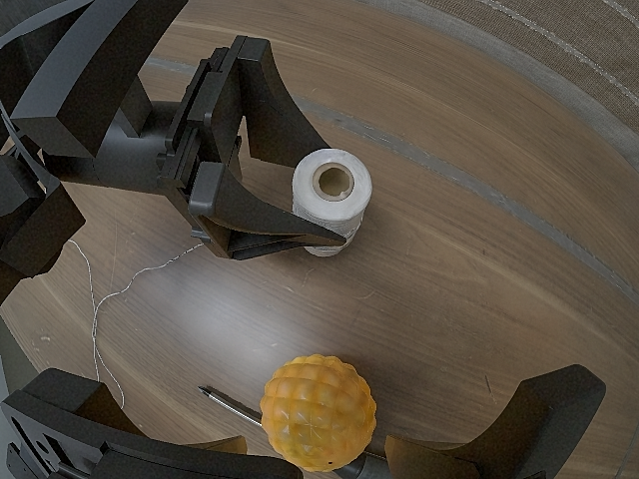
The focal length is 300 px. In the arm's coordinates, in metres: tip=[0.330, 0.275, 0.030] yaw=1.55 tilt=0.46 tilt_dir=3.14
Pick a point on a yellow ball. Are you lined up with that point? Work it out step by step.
Yellow ball: at (332, 418)
Going straight down, the gripper lands at: (316, 423)
Offset right in the image ≈ 0.011 m
Offset up in the image ≈ 0.002 m
Image right, in the arm's axes = (cos(yaw), sin(yaw)) = (cos(1.55), sin(1.55)) = (0.021, 1.000)
Image up, in the arm's axes = (-sin(yaw), cos(yaw)) = (-1.000, 0.021)
Move = offset right × image right + offset up × image up = 0.011 × (0.021, 1.000) + 0.002 × (-1.000, 0.021) = (-0.002, 0.011) m
Goal = tip + move = (0.330, 0.275) + (-0.002, 0.011) = (0.328, 0.286) m
Distance to move = √((-0.002)² + 0.011²) = 0.011 m
Lined up (within 0.02 m)? 0.011 < 0.02, so yes
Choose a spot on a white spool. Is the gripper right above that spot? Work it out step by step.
White spool: at (333, 185)
Going straight down, the gripper lands at: (316, 423)
Offset right in the image ≈ 0.014 m
Offset up in the image ≈ 0.158 m
Image right, in the arm's axes = (cos(yaw), sin(yaw)) = (cos(1.55), sin(1.55)) = (0.021, 1.000)
Image up, in the arm's axes = (-sin(yaw), cos(yaw)) = (-1.000, 0.021)
Move = offset right × image right + offset up × image up = 0.014 × (0.021, 1.000) + 0.158 × (-1.000, 0.021) = (-0.158, 0.017) m
Goal = tip + move = (0.330, 0.275) + (-0.158, 0.017) = (0.172, 0.292) m
Distance to move = √((-0.158)² + 0.017²) = 0.159 m
Lined up (within 0.02 m)? 0.159 ≥ 0.02, so no
